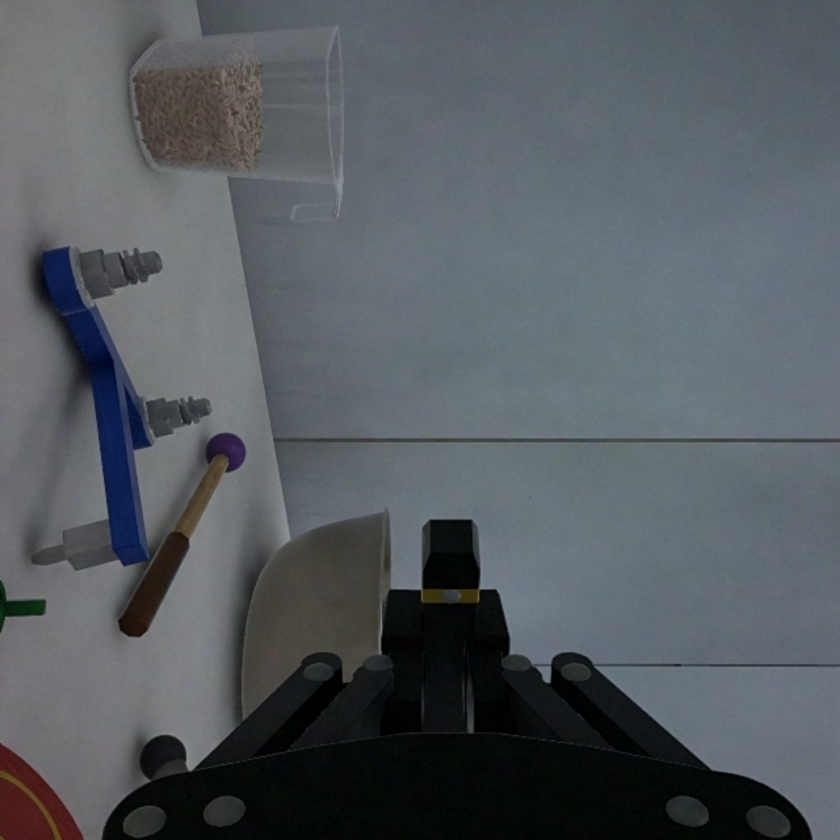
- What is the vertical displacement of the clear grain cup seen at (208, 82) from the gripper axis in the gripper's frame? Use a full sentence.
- In the wrist camera image, the vertical offset of the clear grain cup seen at (208, 82) from the gripper's pointing line is 12 cm up.
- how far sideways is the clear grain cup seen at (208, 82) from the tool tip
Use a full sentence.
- The off-center distance of the clear grain cup seen at (208, 82) from the gripper centerline is 9 cm left.
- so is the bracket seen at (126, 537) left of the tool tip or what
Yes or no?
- Yes.
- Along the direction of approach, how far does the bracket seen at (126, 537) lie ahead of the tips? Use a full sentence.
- Along where the gripper points, the separation between its tips and the bracket seen at (126, 537) is 8 cm.
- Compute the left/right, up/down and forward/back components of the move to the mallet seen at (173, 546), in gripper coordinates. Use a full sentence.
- The hand-frame displacement from the fingertips to the mallet seen at (173, 546) is 11 cm left, 7 cm down and 19 cm forward.
